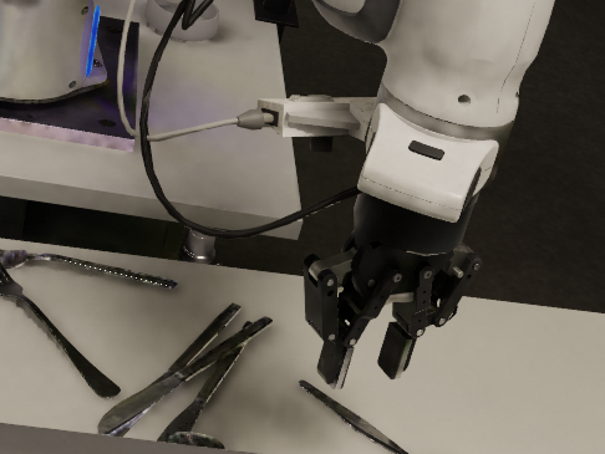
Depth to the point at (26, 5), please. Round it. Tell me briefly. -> Depth: 49 in.
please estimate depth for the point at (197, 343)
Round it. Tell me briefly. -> Around 44 in.
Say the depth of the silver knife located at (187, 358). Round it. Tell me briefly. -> Looks like 43 in.
